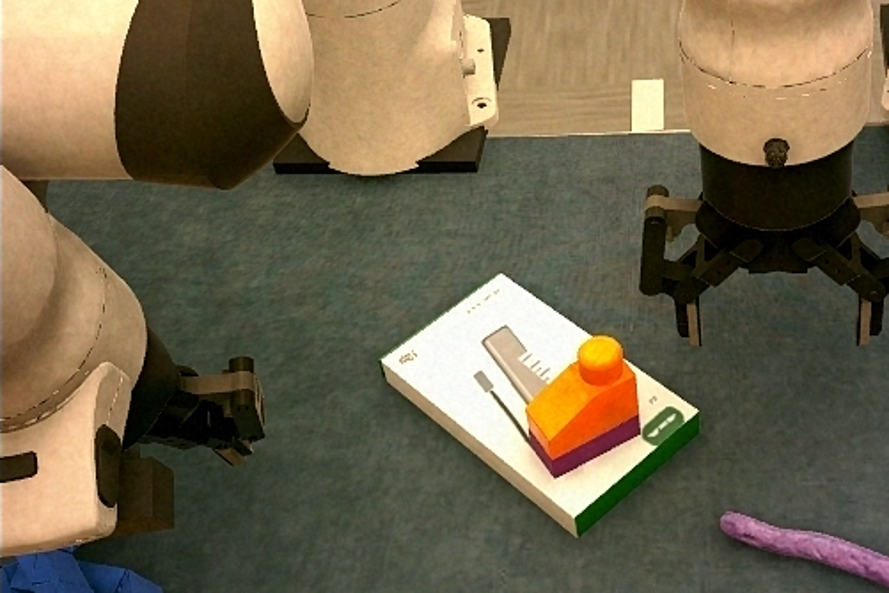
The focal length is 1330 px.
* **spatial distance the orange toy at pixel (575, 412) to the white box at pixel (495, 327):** 14.4 cm
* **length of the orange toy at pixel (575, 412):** 7.4 cm
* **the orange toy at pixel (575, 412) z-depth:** 79.9 cm
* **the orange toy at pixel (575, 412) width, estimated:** 4.6 cm
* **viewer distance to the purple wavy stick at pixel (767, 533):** 79.1 cm
